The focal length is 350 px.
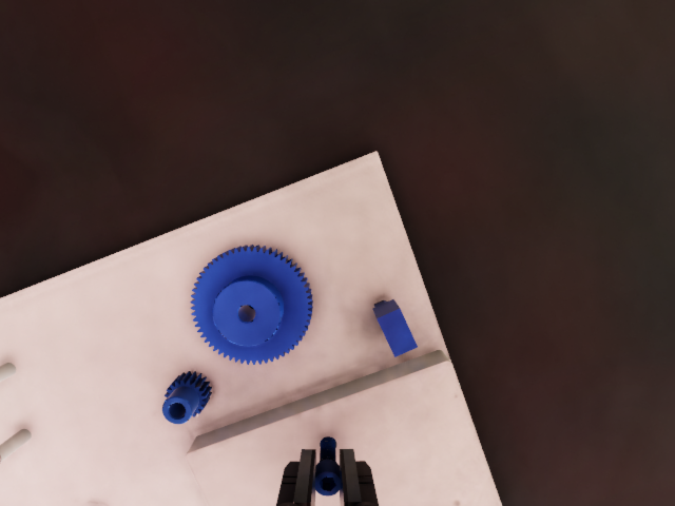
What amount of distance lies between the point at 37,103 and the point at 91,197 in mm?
53

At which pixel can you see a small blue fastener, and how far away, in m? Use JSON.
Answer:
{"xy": [327, 480], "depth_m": 0.164}

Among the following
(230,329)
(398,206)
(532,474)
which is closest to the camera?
(230,329)

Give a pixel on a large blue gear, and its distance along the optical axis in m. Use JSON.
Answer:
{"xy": [272, 311], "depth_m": 0.167}

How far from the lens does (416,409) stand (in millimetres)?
184

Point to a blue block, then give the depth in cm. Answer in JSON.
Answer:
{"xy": [401, 339], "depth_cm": 16.5}

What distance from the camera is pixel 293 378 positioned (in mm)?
194

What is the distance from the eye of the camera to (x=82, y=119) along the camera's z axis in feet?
0.582

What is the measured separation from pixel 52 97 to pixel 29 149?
3.0 centimetres

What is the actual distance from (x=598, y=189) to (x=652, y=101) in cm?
5.0

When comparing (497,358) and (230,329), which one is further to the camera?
(497,358)

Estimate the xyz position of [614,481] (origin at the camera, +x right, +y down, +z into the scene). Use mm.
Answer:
(168, 138, 217)

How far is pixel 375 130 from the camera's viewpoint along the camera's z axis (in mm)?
183

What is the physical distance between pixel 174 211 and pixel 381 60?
133 mm

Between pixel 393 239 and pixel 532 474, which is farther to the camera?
pixel 532 474

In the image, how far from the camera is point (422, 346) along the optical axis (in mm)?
194

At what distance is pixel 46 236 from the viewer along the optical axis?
0.608 ft

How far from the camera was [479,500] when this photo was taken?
0.193 m

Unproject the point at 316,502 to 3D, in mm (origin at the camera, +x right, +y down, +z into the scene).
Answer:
(-11, 136, 190)

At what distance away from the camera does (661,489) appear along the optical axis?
219 millimetres

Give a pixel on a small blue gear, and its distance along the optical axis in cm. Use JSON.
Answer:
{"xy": [181, 397], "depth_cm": 17.2}
